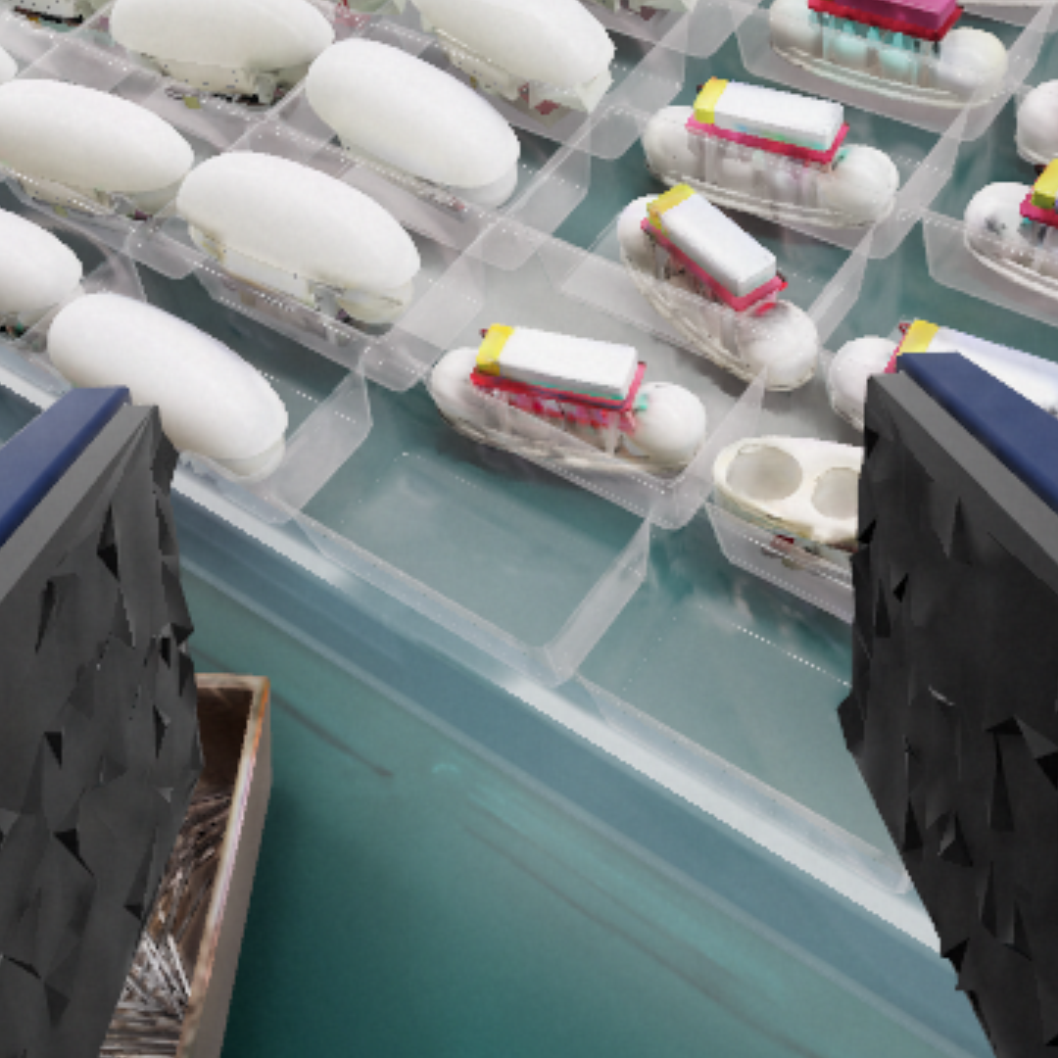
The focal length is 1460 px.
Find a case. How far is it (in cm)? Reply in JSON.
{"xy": [245, 195], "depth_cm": 31.3}
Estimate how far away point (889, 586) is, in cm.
8.2
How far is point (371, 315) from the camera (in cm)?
31.4
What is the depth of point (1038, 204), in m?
0.296
